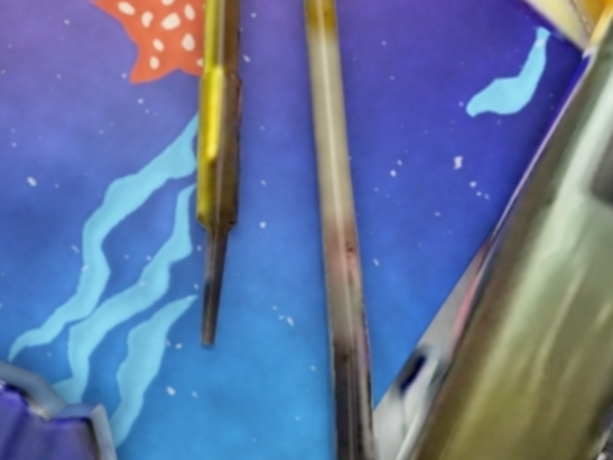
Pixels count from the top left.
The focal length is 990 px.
Measured from the camera, the green vape pen at 549,275 is 13.8 cm away.
The camera sees the point at 369,8 at a depth of 15.0 cm.
From the viewpoint of this photo, the point at 75,189 is 14.7 cm away.
In this image, the depth of the point at 363,222 is roughly 14.9 cm.
The estimated depth of the point at 409,67 from the camera is 15.0 cm.
